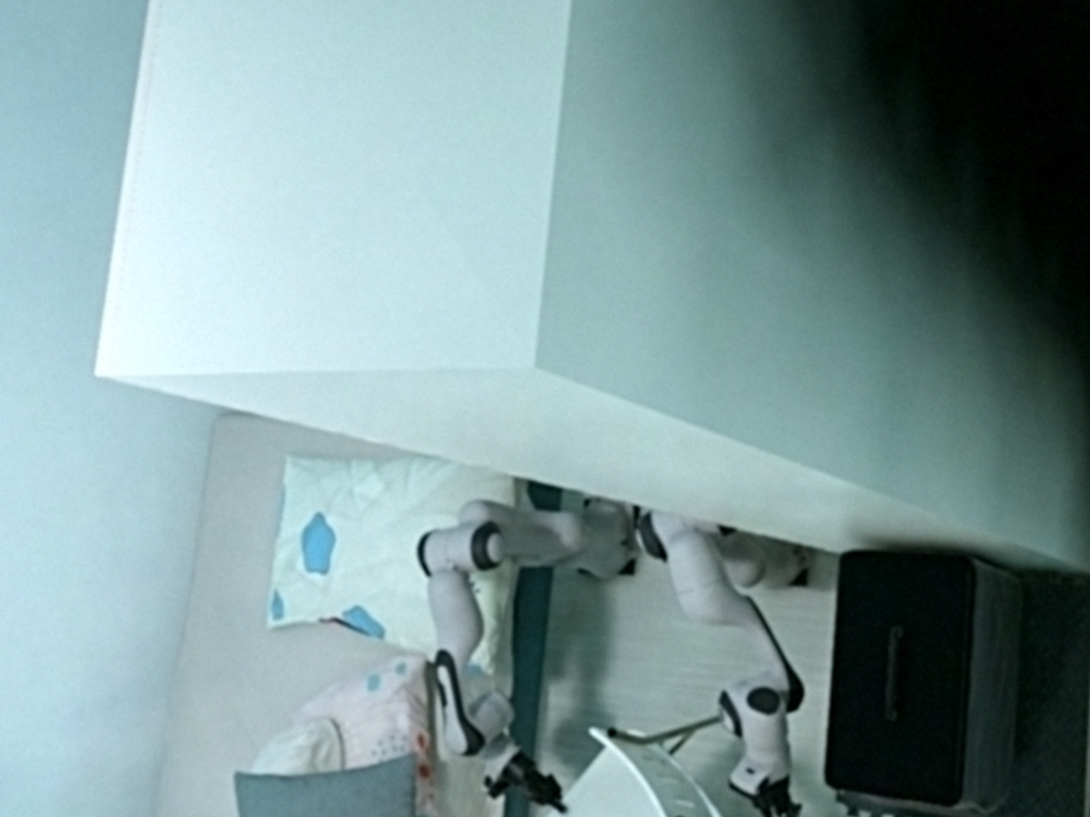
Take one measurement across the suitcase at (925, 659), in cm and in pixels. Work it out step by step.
Actual size ≈ 46.6 cm
Edge pixels: (915, 808), (933, 553)
Size in the image = √((933 - 915)² + (808 - 553)²) = 256 px
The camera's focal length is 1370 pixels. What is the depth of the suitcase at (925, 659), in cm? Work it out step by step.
Depth = focal length × actual size / size in the image = 1370 × 46.6 / 256 = 249.4 cm
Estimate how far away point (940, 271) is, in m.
2.072
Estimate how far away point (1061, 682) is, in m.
3.105
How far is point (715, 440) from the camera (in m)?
1.467
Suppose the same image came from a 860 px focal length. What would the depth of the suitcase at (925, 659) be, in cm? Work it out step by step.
Depth = focal length × actual size / size in the image = 860 × 46.6 / 256 = 156.5 cm
